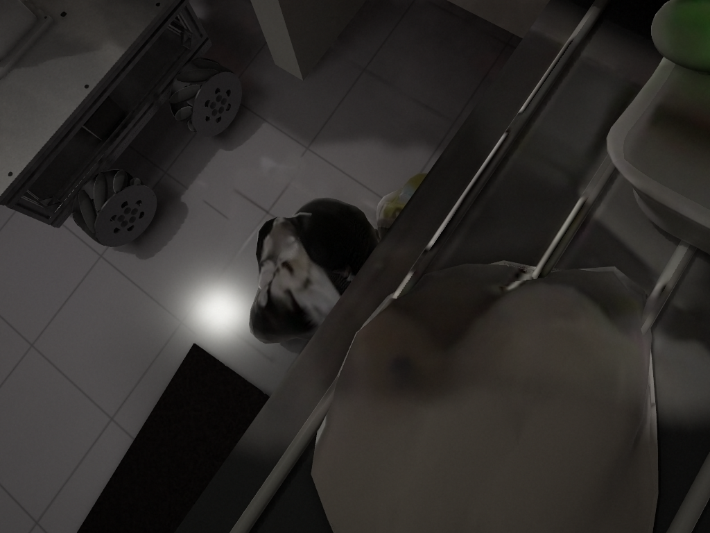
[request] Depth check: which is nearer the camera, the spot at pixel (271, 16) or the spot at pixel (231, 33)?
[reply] Of the spot at pixel (271, 16) and the spot at pixel (231, 33), the lower depth value goes to the spot at pixel (271, 16).
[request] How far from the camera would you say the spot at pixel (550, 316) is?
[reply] The estimated depth of the spot at pixel (550, 316) from the camera is 331 mm.
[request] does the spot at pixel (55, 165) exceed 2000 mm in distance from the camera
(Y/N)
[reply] N
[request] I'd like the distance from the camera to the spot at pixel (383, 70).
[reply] Seen from the camera, the spot at pixel (383, 70) lies at a depth of 1252 mm.
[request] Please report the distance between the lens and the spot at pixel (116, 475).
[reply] The spot at pixel (116, 475) is at a depth of 1059 mm.
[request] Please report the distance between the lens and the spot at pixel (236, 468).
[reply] The distance from the camera to the spot at pixel (236, 468) is 354 mm.
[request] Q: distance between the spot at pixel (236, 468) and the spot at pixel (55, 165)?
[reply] The spot at pixel (236, 468) and the spot at pixel (55, 165) sit about 1038 mm from each other.
